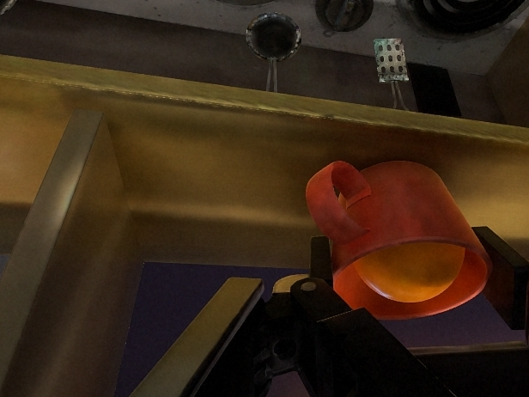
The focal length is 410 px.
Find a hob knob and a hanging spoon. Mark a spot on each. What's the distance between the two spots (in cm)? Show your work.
Hob knob: pixel (349, 8), depth ≈ 36.0 cm
Hanging spoon: pixel (276, 27), depth ≈ 31.8 cm
Offset in the image plane ≈ 6.7 cm
Depth offset = 36.0 - 31.8 = 4.2 cm
Straight-line distance = √(offset in the image plane² + depth offset²) = √(6.7² + 4.2²) = 7.9 cm
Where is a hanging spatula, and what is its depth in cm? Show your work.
Pixel: (386, 79)
Edge pixels: (378, 76), (406, 72)
Span in pixels = √((406 - 378)² + (76 - 72)²) = 28 px
Real span ≈ 2.4 cm
Depth = focal length × real span / span in pixels = 410 × 2.4 / 28 = 35.1 cm
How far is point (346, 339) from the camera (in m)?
0.084
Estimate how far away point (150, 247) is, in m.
0.212
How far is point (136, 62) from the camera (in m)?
0.347
